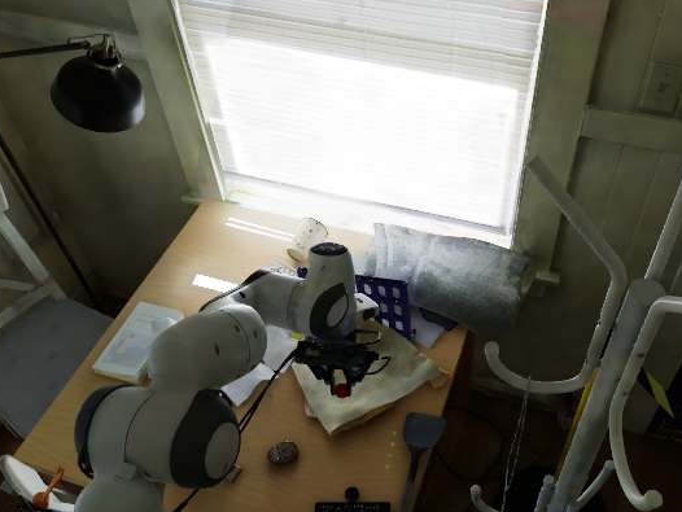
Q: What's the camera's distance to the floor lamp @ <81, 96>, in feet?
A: Along the camera's viewing axis, the floor lamp @ <81, 96> is 5.2ft out.
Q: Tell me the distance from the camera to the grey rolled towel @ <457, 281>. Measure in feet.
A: The grey rolled towel @ <457, 281> has a depth from the camera of 5.7ft.
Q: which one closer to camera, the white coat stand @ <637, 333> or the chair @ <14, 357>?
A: Between the white coat stand @ <637, 333> and the chair @ <14, 357>, the lens is nearest to the white coat stand.
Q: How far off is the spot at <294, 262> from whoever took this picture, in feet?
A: The camera's distance to the spot at <294, 262> comes out to 6.3ft.
